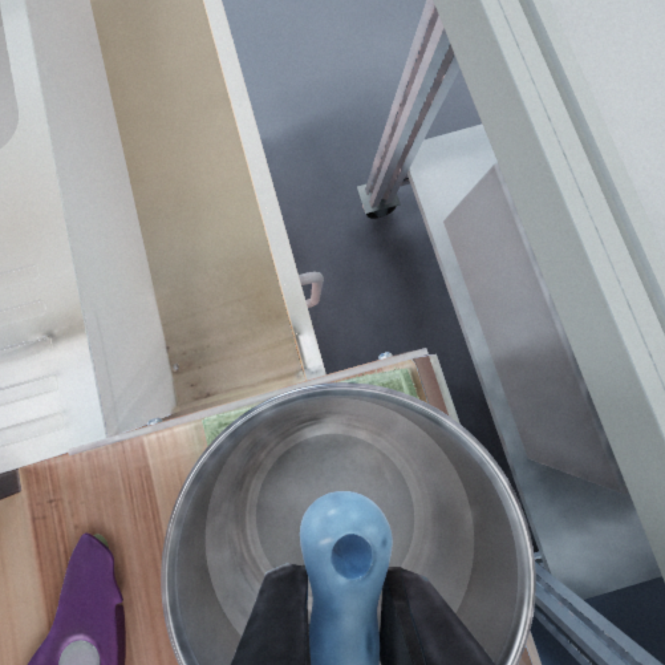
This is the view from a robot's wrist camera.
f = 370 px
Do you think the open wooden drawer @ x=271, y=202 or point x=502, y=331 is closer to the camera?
Of the open wooden drawer @ x=271, y=202 and point x=502, y=331, the camera is closer to the open wooden drawer @ x=271, y=202.
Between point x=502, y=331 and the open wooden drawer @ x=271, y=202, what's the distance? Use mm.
Measured point to point, point x=502, y=331 and the open wooden drawer @ x=271, y=202 are 347 millimetres apart.
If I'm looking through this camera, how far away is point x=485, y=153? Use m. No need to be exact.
Seen from the camera, point x=485, y=153 lies at a depth of 0.57 metres.
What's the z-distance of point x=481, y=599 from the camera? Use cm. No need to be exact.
From where the picture was taken, point x=481, y=599 is about 14 centimetres away.
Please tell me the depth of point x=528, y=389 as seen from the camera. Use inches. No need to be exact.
Point x=528, y=389 lies at roughly 19 inches from the camera.
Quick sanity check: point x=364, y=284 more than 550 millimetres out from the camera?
Yes.
